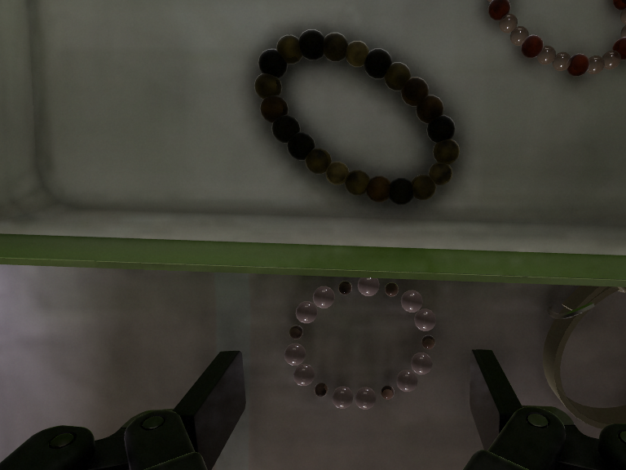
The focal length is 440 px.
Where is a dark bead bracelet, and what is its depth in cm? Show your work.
Pixel: (271, 112)
Edge pixels: (263, 51), (448, 182)
Apparent size = sqrt((448 - 263)^2 + (182 - 51)^2) = 227 px
True size ≈ 8.1 cm
Distance from the camera = focal length * true size / apparent size = 440 * 8.1 / 227 = 15.7 cm
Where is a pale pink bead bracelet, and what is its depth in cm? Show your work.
Pixel: (412, 305)
Edge pixels: (405, 292), (431, 328)
Apparent size = sqrt((431 - 405)^2 + (328 - 292)^2) = 44 px
True size ≈ 1.7 cm
Distance from the camera = focal length * true size / apparent size = 440 * 1.7 / 44 = 17.0 cm
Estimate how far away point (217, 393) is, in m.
0.128
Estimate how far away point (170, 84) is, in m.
0.167
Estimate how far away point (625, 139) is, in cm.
16.6
